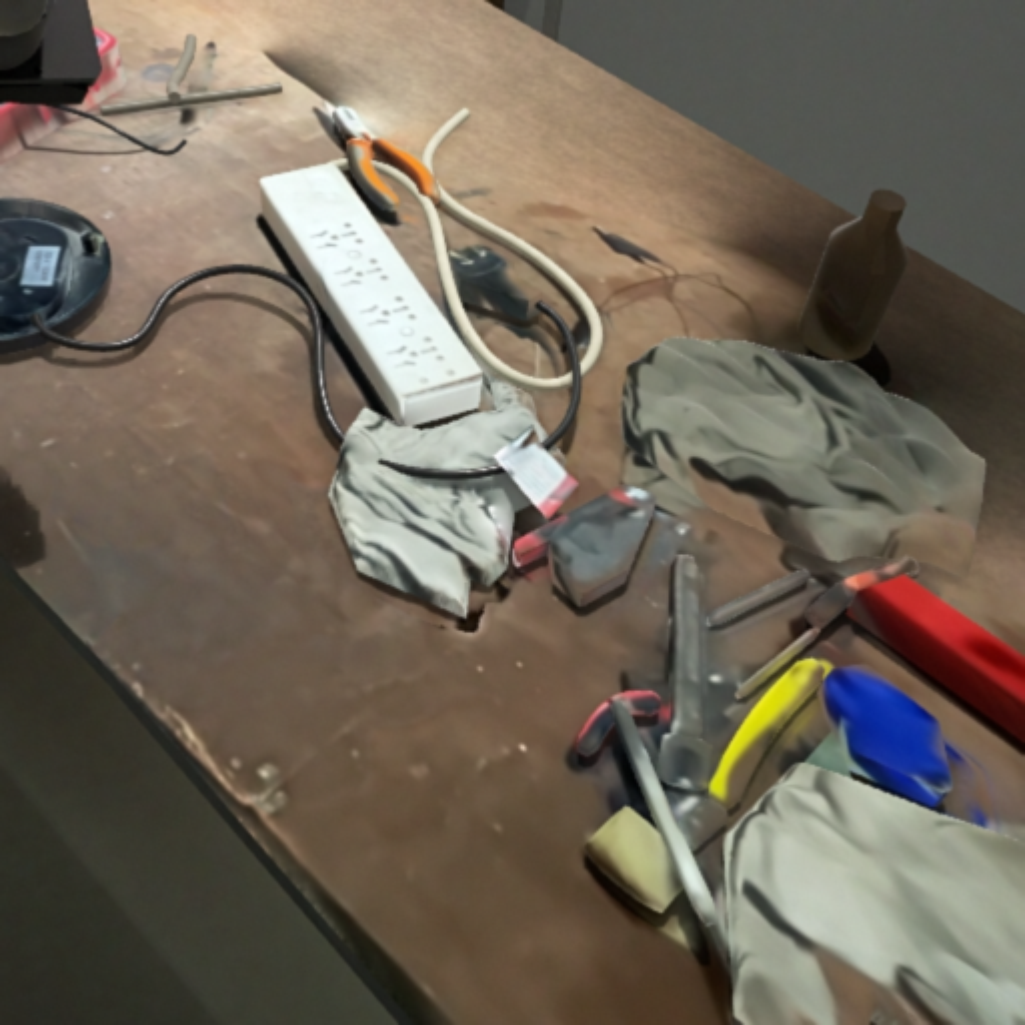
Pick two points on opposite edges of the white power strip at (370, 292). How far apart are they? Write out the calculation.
Real span ≈ 6.6 cm
Edge pixels: (330, 319), (408, 267)
Span in the image = √((408 - 330)² + (319 - 267)²) = 94 px
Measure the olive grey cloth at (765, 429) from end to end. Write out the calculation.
Real span ≈ 24.8 cm
Edge pixels: (624, 368), (978, 522)
Span in the image = √((978 - 624)² + (522 - 368)²) = 386 px
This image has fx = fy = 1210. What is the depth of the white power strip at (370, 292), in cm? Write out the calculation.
Distance from the camera = focal length × real span / span in the image = 1210 × 6.6 / 94 = 85.0 cm
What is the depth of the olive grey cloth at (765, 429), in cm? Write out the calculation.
Distance from the camera = focal length × real span / span in the image = 1210 × 24.8 / 386 = 77.7 cm
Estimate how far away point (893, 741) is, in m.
0.66
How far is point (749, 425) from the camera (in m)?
0.79
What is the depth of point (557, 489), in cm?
74.0
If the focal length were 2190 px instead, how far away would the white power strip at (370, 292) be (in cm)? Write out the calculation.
Distance from the camera = focal length × real span / span in the image = 2190 × 6.6 / 94 = 153.8 cm
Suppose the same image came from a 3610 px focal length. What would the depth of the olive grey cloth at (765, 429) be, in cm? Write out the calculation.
Distance from the camera = focal length × real span / span in the image = 3610 × 24.8 / 386 = 231.9 cm
